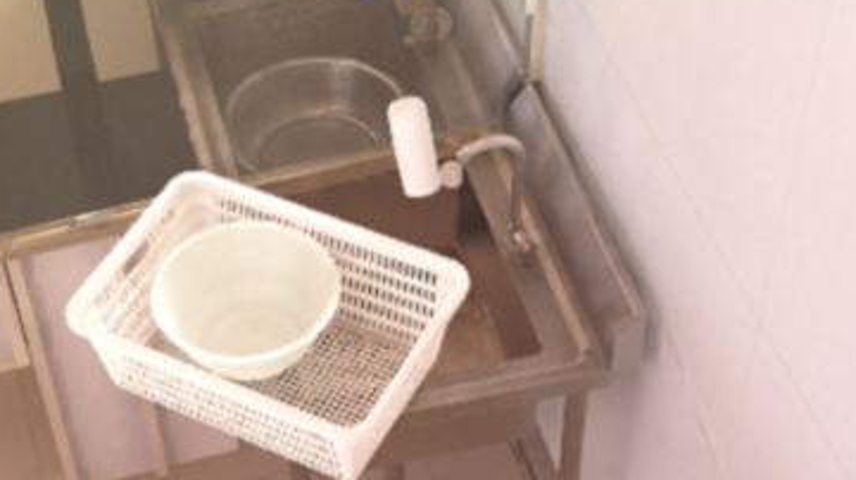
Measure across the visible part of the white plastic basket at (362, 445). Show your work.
Real span ≈ 54.6 cm
Edges: (112, 249), (420, 380)
Span in the image = √((420 − 112)² + (380 − 249)²) = 335 px
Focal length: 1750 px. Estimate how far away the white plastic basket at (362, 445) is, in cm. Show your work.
Distance from the camera = focal length × real span ÷ span in the image = 1750 × 54.6 ÷ 335 = 285.2 cm
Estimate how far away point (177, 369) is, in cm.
268.2
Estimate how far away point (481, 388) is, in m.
2.847
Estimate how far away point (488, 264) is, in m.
3.171
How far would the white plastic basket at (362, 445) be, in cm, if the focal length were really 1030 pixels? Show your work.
Distance from the camera = focal length × real span ÷ span in the image = 1030 × 54.6 ÷ 335 = 167.9 cm
